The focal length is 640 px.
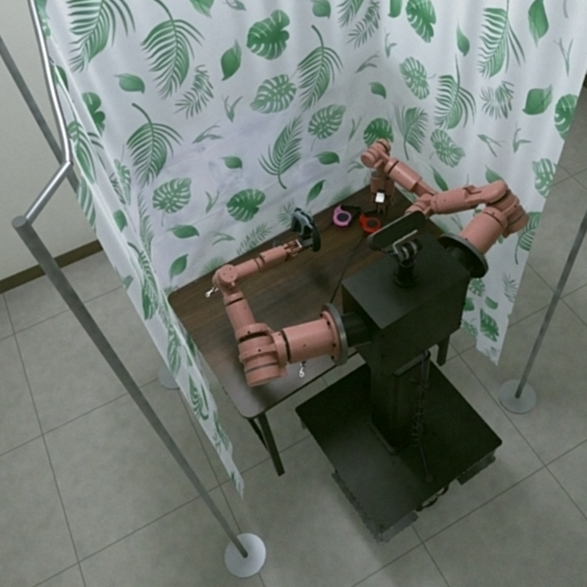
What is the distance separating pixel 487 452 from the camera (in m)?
2.359

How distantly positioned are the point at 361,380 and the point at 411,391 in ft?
1.667

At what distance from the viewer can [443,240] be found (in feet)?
5.886

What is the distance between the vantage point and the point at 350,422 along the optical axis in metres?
2.484

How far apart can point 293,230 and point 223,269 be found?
0.318m

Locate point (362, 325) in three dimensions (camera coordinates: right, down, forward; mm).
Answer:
(179, 85, 1674)

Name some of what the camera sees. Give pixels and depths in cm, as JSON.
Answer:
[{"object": "grey retractable leash housing", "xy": [302, 220], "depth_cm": 209.1}]

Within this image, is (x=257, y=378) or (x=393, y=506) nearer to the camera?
(x=257, y=378)

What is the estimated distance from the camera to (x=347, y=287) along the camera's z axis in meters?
1.667

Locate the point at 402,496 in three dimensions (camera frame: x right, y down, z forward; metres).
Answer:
(0.387, 0.722, 2.306)

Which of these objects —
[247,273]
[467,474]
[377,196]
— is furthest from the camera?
[467,474]

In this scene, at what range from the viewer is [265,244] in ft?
8.117

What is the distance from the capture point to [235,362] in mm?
2196

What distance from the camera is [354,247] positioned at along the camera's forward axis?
2.415 m

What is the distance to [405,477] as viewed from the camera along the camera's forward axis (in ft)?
7.686

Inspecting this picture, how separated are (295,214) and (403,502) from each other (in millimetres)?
1085

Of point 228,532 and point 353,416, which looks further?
point 353,416

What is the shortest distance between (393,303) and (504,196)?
49.5 centimetres
